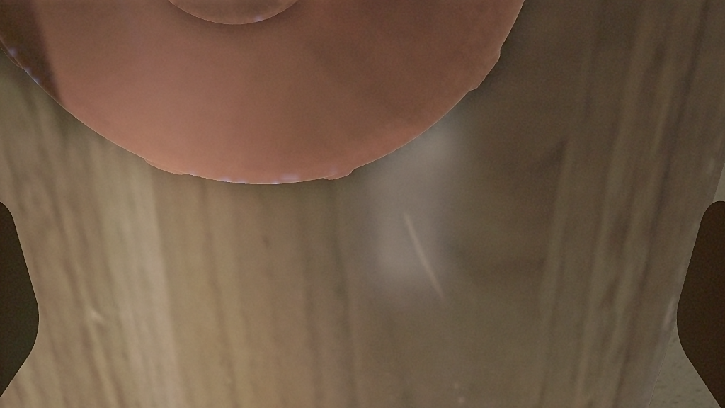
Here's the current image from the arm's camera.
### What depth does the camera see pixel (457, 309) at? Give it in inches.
5.4 in

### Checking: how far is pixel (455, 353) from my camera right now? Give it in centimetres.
14.3 cm

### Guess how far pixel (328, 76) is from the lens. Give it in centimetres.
9.6 cm

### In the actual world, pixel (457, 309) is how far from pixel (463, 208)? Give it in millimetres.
24 mm

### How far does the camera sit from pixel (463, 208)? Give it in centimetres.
12.6 cm

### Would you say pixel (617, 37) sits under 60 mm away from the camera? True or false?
false

